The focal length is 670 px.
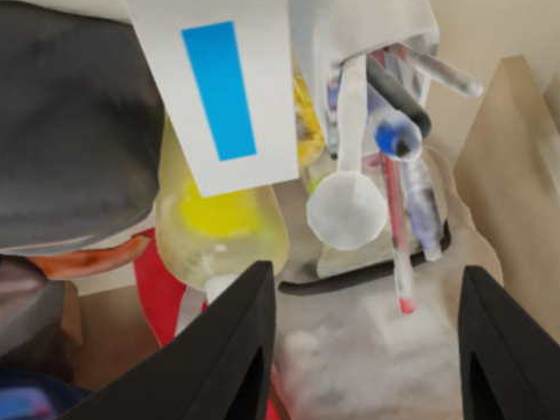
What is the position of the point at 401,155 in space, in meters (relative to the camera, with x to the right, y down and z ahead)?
(0.035, -0.016, 0.190)

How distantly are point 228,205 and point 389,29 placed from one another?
0.567 ft

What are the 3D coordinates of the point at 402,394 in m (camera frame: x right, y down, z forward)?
(0.081, 0.121, 0.439)

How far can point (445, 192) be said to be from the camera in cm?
47.8

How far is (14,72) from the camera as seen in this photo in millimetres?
304

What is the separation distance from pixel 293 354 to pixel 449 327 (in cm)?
12.0

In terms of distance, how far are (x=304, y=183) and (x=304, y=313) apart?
3.85 inches

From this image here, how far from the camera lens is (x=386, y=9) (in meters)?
0.24

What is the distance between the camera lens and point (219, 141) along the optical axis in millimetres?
294

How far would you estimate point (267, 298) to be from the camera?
0.11m

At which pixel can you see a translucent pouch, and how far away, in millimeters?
(344, 265), 441 millimeters

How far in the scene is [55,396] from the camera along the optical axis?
44.3 centimetres

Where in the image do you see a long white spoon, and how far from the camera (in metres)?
(351, 209), 0.132 metres

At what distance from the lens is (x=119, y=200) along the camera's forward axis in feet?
1.06

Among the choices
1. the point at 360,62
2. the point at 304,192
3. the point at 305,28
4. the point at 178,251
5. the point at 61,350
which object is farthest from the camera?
the point at 61,350

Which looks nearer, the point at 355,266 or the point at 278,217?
the point at 278,217

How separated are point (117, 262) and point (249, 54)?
0.19 meters

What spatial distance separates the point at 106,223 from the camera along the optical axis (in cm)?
32.1

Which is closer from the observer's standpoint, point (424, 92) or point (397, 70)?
point (424, 92)
